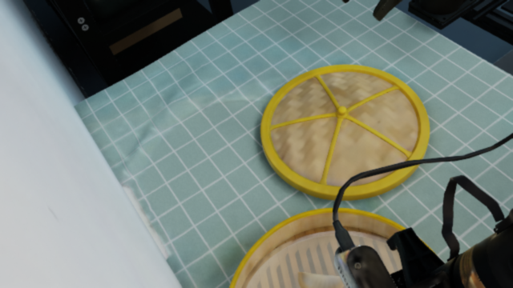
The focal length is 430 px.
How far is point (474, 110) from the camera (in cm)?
67.4
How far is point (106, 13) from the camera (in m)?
1.502
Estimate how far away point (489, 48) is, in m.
1.735
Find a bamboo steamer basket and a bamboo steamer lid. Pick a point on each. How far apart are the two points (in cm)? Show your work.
Bamboo steamer basket: at (300, 222), depth: about 55.2 cm
Bamboo steamer lid: at (390, 127), depth: about 64.8 cm
Offset across the image: about 19.0 cm
Depth offset = 64.8 - 55.2 = 9.6 cm
Distance = sqrt(offset across the image^2 + depth offset^2) = sqrt(19.0^2 + 9.6^2) = 21.3 cm
